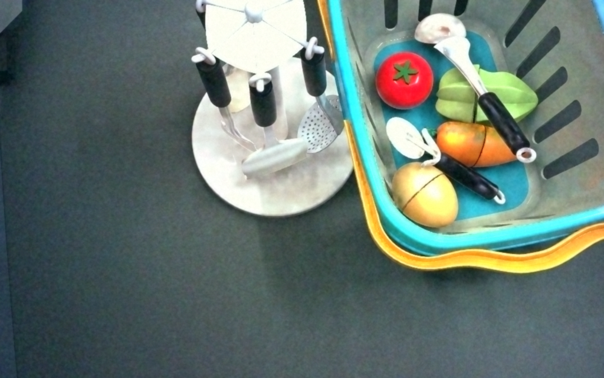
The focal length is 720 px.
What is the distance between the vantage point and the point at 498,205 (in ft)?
1.882

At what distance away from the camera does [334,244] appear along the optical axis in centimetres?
57.3

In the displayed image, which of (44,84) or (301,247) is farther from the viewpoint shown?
(44,84)

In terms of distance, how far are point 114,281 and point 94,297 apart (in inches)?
0.79

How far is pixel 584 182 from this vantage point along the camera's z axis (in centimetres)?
50.7

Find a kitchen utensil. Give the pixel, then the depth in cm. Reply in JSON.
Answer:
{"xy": [436, 31], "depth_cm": 57.3}

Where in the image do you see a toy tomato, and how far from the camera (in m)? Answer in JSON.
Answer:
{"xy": [403, 84], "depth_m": 0.564}

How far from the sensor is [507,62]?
599 mm

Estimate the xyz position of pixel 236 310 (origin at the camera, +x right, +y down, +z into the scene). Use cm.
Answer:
(-5.1, 9.5, 56.1)

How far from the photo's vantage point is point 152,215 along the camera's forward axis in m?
0.584

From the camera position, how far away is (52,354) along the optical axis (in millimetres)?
557

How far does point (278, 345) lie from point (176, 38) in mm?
277

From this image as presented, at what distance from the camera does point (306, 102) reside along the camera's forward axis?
23.33 inches

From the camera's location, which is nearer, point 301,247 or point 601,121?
point 601,121

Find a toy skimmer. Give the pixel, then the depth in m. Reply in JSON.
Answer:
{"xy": [317, 71], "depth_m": 0.424}

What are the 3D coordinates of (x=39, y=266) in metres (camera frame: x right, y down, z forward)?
(-0.211, 0.062, 0.576)

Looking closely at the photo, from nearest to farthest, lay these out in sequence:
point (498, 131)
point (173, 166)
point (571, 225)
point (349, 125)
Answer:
point (571, 225) → point (349, 125) → point (498, 131) → point (173, 166)

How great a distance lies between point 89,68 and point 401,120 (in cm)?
27.4

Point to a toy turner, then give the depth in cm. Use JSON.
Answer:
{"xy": [286, 155], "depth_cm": 51.5}

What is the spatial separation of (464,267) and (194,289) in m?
0.213

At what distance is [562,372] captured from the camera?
54.1 centimetres
